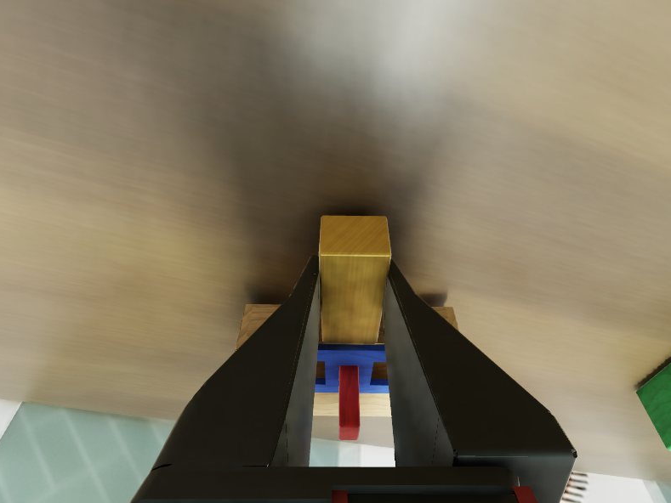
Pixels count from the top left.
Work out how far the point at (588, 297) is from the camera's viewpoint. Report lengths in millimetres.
167 mm
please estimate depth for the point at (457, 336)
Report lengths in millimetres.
88 mm
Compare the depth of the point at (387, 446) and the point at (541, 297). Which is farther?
The point at (387, 446)
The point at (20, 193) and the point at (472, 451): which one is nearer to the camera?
The point at (472, 451)
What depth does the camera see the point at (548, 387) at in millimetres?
238 mm
